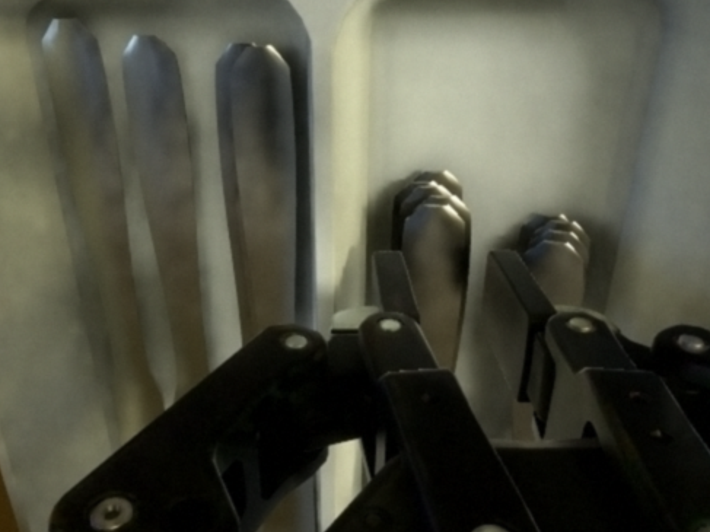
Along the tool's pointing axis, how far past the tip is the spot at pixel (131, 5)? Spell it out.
three centimetres
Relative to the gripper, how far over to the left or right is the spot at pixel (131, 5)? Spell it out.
left eight centimetres
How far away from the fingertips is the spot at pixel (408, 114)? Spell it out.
five centimetres
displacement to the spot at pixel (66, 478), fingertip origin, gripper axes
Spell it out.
left twelve centimetres / down eight centimetres / forward two centimetres
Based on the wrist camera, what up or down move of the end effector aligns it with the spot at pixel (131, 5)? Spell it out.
up seven centimetres
